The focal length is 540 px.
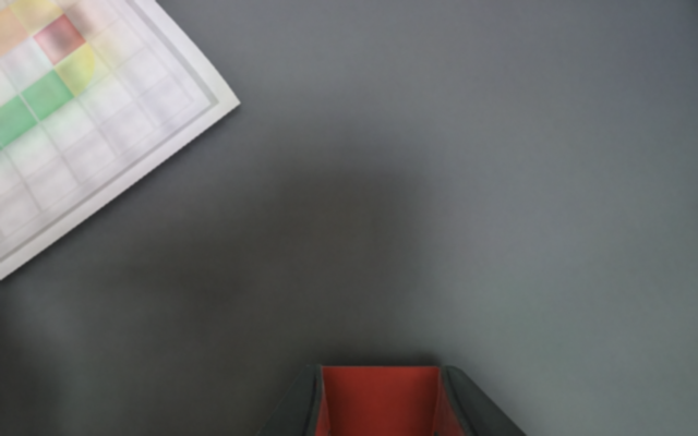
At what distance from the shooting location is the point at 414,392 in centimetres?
10.6

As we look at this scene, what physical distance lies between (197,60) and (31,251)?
5.5cm

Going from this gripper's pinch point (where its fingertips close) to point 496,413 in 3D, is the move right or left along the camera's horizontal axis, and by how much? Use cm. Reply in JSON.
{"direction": "right", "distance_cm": 1.8}

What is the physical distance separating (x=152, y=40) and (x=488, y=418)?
106 mm

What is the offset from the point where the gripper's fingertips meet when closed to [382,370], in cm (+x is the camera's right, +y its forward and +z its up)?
(0.1, 0.1, 0.5)

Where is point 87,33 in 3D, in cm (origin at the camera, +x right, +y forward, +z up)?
(-6.0, 12.4, 4.3)

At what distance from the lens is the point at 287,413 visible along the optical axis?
0.083 m

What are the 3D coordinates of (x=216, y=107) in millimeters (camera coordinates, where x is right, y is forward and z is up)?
(-29, 119, 24)

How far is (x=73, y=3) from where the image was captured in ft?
0.411

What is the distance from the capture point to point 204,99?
120 millimetres

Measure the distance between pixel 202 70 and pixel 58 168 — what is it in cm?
3.8

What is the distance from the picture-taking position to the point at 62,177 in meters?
0.118

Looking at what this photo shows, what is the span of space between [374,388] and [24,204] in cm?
8.5

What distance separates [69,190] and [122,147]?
1.5cm

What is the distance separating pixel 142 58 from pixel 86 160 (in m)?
0.026

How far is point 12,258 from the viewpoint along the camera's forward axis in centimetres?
11.4

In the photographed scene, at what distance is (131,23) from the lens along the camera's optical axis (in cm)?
12.4

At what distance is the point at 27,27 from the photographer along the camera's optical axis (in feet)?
0.409

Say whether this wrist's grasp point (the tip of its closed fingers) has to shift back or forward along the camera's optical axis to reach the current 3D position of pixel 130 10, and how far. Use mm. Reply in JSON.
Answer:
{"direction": "forward", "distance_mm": 18}

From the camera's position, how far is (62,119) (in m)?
0.121

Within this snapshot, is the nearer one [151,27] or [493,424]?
[493,424]

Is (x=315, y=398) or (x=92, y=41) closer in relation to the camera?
(x=315, y=398)

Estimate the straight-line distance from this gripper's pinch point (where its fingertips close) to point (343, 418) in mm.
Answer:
8

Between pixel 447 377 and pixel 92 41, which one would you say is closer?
pixel 447 377

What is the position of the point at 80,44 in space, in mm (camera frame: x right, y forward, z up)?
(-62, 124, 40)
